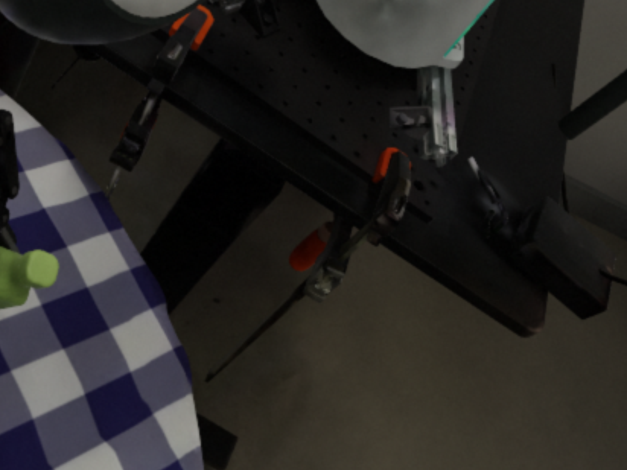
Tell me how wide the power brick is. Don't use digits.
One hundred three millimetres
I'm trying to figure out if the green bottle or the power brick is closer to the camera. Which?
The green bottle
